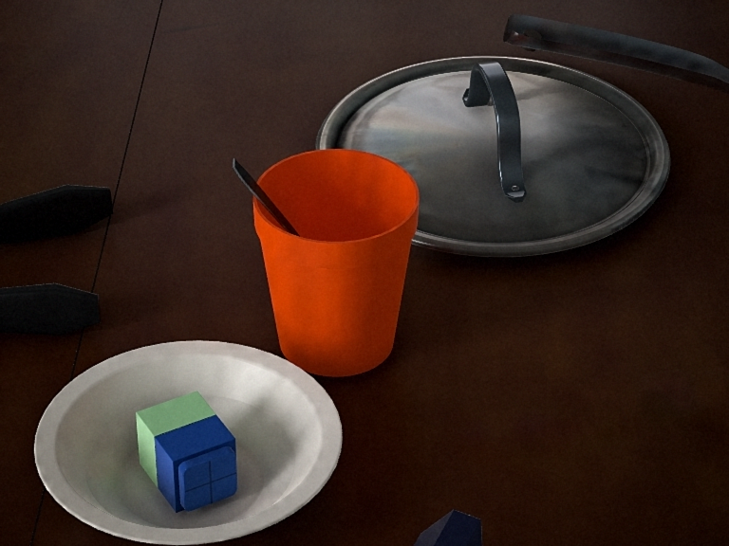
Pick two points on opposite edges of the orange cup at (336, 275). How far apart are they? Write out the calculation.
Real span ≈ 11.1 cm
Endpoints: (336, 149), (336, 377)
Span in pixels = 377 − 149 = 228 px
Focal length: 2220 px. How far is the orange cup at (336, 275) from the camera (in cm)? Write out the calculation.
Depth = focal length × real span ÷ span in pixels = 2220 × 11.1 ÷ 228 = 108.1 cm
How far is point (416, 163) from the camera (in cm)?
120.7
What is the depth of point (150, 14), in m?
1.361
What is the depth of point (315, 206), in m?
1.094
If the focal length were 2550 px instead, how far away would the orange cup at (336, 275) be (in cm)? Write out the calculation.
Depth = focal length × real span ÷ span in pixels = 2550 × 11.1 ÷ 228 = 124.1 cm
